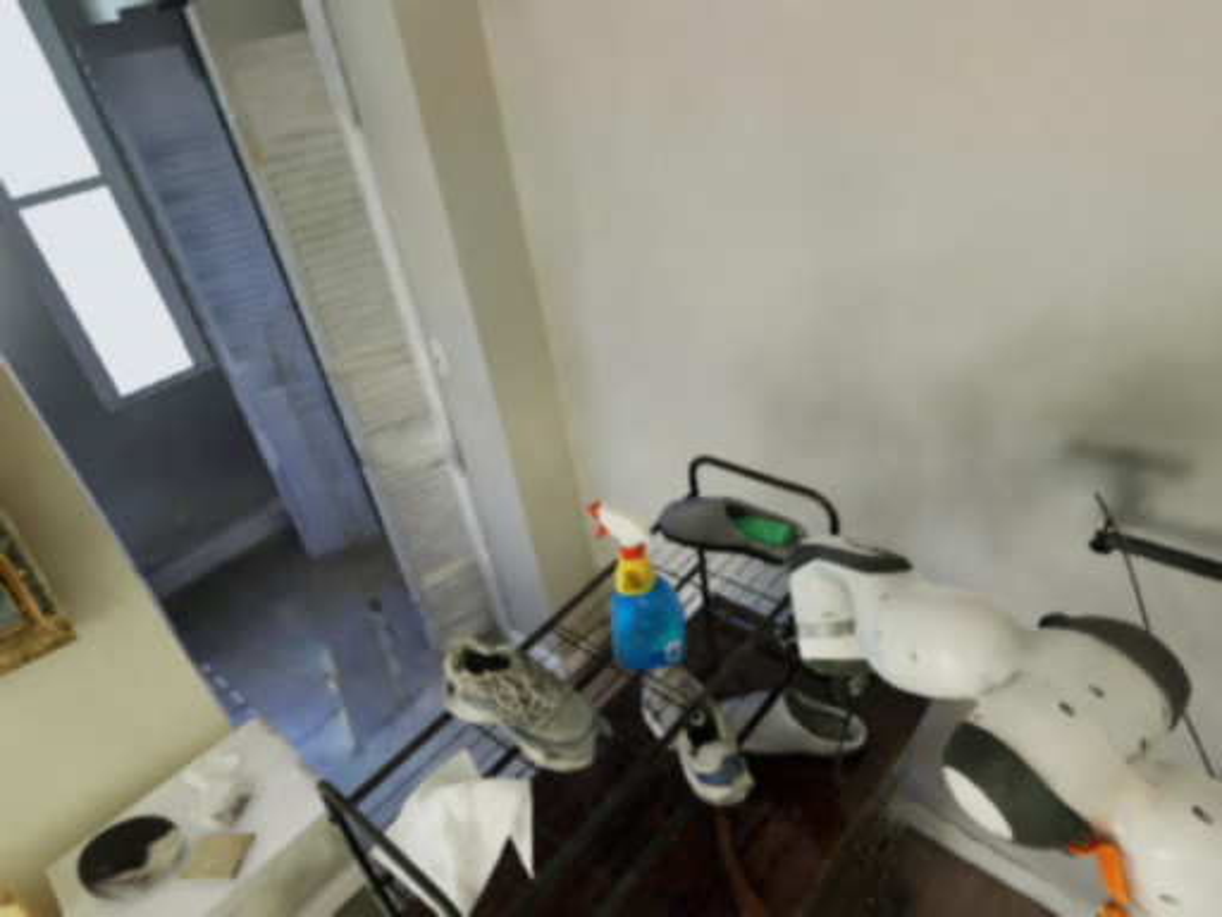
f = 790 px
**Tell me how wide the grey sneaker at [526, 688] is. Give it in inches.**
4.1

**Give me the longest visible dimension of the grey sneaker at [526, 688]. Give it in inches.**
9.9

**The grey sneaker at [526, 688] and the black shoe rack at [559, 865]: distance in inches?**
8.5

